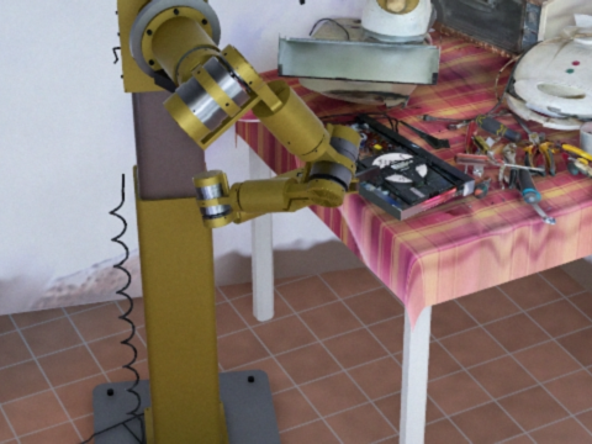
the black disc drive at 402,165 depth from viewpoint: 3.20 m
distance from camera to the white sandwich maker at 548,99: 3.37 m
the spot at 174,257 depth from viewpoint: 3.21 m
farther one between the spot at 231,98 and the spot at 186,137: The spot at 186,137
